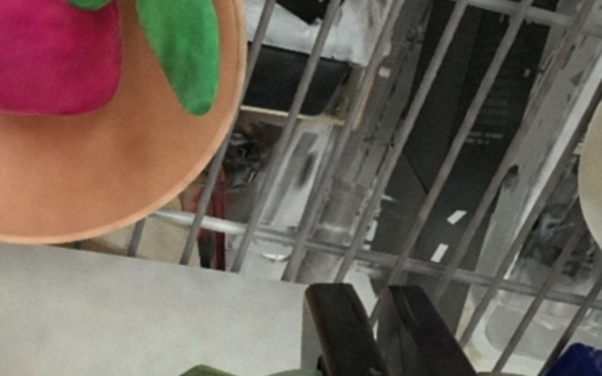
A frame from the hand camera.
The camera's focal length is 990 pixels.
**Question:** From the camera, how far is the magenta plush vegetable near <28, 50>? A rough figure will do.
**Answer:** 0.26 m.

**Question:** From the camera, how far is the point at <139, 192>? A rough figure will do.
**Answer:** 0.30 m.

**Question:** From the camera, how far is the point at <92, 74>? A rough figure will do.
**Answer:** 0.27 m.

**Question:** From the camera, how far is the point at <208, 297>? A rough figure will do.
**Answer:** 0.35 m.

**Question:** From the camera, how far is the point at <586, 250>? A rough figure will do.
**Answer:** 0.99 m.

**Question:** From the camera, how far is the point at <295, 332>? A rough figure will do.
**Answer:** 0.35 m.

